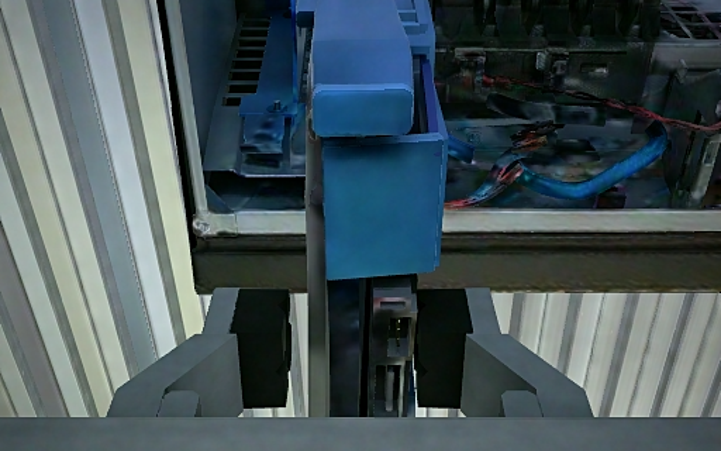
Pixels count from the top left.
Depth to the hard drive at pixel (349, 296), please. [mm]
154

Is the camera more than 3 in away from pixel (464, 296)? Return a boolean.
True

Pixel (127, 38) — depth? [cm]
46.6

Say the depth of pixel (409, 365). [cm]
17.1

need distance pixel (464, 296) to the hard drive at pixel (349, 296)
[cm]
2.3

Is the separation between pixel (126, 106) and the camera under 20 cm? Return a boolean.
False

